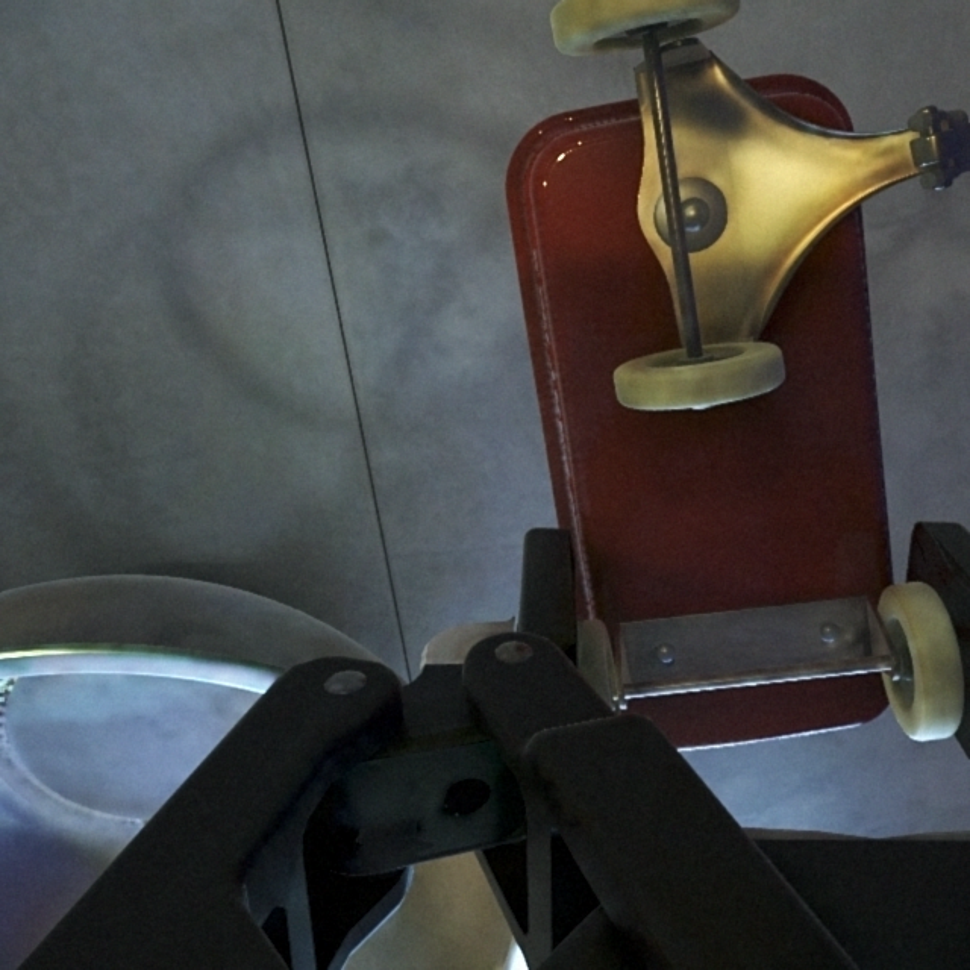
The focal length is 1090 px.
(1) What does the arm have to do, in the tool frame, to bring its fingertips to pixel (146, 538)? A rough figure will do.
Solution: 13 centimeters left, 3 centimeters down and 10 centimeters forward
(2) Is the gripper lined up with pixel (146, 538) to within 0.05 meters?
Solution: no
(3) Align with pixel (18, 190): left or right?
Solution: left
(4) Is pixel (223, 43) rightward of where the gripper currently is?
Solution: no
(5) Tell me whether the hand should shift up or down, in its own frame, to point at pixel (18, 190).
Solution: up
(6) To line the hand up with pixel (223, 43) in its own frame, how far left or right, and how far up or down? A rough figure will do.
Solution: 9 centimeters left and 8 centimeters up
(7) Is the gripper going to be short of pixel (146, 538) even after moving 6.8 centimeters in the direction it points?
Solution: yes
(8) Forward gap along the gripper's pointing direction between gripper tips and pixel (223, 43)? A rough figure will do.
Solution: 7 centimeters
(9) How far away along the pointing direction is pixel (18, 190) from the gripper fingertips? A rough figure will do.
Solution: 7 centimeters
